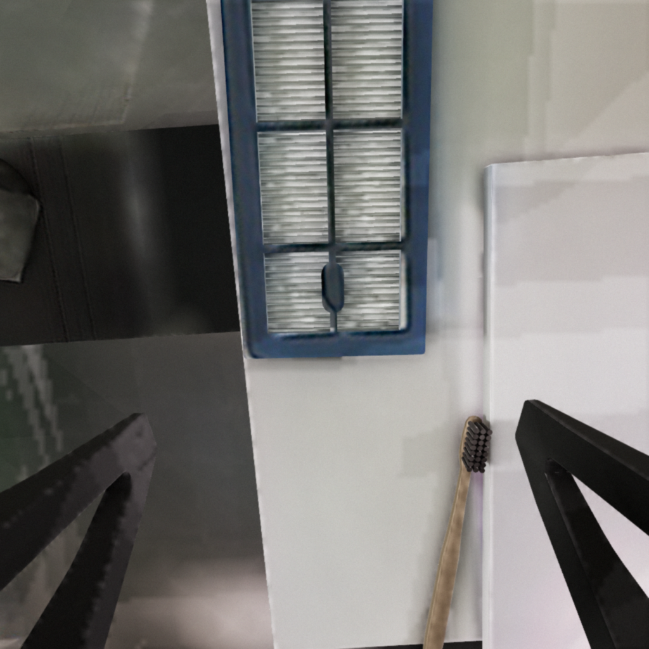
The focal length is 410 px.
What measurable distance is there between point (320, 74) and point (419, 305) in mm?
110

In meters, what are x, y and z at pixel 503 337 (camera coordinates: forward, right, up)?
(0.201, 0.088, -0.006)

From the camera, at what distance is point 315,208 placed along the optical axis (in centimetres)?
18.7

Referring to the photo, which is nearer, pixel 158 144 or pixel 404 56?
pixel 404 56

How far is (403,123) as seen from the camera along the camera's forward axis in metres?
0.175

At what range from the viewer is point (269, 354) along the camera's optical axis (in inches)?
7.64

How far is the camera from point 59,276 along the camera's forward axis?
0.528 meters

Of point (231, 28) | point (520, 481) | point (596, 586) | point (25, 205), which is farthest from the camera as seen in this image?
point (25, 205)

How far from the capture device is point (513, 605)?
0.231 metres

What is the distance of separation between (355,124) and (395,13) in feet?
0.156

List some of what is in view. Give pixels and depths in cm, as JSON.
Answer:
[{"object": "blue filter", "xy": [300, 69], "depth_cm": 17.5}, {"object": "toothbrush", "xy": [471, 434], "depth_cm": 20.7}]

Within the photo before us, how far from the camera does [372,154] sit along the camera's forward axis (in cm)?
18.1

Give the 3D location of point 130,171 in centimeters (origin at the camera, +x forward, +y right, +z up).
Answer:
(50.4, -24.0, 18.9)

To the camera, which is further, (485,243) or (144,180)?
(144,180)

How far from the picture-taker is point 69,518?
0.250 ft

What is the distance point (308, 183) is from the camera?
183 millimetres

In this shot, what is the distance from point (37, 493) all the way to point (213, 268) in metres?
0.478

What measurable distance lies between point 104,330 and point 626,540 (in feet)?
1.864
